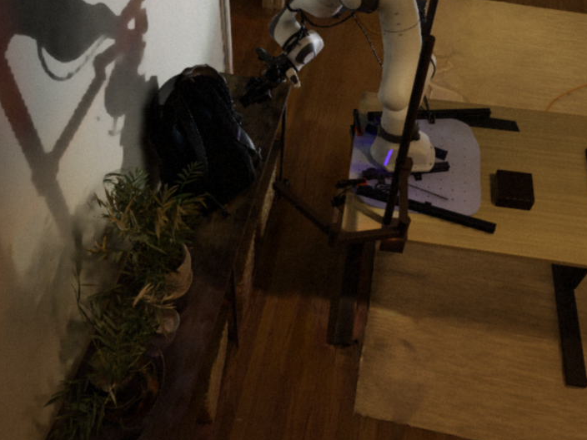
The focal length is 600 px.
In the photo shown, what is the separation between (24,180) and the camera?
1319mm

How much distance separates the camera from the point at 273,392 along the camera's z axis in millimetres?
2567

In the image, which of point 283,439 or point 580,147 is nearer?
point 580,147

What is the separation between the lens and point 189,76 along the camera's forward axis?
209.0 centimetres

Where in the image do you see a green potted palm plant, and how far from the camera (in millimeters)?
[158,259], 1762 millimeters

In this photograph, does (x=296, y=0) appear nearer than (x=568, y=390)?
Yes

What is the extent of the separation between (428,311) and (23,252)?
1.929 m

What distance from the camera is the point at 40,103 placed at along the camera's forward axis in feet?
4.345

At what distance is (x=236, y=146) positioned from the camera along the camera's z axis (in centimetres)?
211.7

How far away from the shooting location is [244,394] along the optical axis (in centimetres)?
255.5

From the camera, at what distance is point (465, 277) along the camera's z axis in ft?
9.593

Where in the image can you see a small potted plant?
[114, 372]

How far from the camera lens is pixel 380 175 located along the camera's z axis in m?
2.091

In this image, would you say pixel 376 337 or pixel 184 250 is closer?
pixel 184 250

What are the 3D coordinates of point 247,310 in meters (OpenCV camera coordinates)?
(-0.215, 0.417, 2.786)

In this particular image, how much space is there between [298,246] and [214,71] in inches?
45.32

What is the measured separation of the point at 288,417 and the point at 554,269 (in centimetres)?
143.1

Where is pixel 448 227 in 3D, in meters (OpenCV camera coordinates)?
(0.505, 0.025, 2.003)

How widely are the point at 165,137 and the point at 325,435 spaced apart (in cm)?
137.3
